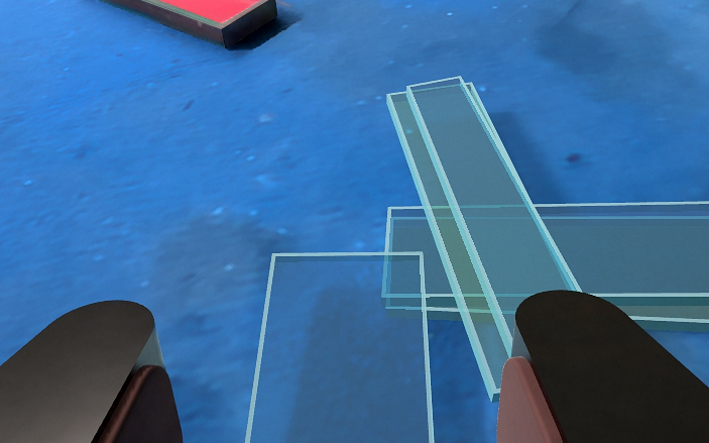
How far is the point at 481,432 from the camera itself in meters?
0.178

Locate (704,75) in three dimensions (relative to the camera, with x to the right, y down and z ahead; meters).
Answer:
(0.168, -0.070, 0.298)

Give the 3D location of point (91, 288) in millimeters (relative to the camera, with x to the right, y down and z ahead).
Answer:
(-92, 23, 220)

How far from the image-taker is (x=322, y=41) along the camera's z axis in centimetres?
33.3

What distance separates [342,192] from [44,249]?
0.114 meters

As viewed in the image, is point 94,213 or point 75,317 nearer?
point 75,317

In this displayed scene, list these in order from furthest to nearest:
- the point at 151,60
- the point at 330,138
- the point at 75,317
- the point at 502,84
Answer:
the point at 151,60 > the point at 502,84 > the point at 330,138 > the point at 75,317

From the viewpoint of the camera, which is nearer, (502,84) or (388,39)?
(502,84)

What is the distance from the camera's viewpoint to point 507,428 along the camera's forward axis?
0.114 m

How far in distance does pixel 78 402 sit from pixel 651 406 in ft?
0.292

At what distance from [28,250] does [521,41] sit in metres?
0.251

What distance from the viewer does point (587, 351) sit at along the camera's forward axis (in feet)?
0.349

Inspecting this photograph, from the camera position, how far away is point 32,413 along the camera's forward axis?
9.8 centimetres

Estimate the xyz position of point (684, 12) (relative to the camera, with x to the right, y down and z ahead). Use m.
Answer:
(0.181, -0.114, 0.341)

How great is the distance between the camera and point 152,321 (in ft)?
0.387

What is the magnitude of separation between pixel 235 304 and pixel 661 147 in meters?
0.186

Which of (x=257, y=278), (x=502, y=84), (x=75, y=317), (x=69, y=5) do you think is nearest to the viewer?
(x=75, y=317)

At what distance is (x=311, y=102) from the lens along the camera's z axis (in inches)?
11.58

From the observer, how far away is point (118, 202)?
0.822 feet

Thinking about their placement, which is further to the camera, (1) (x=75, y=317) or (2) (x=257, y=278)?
(2) (x=257, y=278)

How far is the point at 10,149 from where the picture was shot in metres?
0.277

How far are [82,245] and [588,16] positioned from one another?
281 millimetres

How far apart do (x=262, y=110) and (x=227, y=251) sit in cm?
8.8
